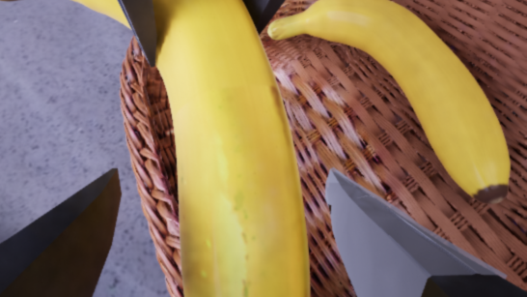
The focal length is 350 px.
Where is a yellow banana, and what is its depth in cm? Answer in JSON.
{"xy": [472, 142], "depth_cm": 19.2}
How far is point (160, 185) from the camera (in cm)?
16.8
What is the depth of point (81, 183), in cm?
26.4
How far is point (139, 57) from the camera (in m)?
0.23
